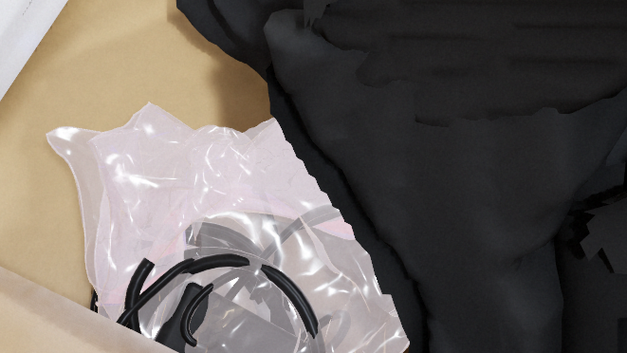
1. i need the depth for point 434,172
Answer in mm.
635 mm.
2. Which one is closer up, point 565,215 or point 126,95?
Point 565,215 is closer.
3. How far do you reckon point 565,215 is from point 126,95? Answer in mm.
Straight line: 243 mm.
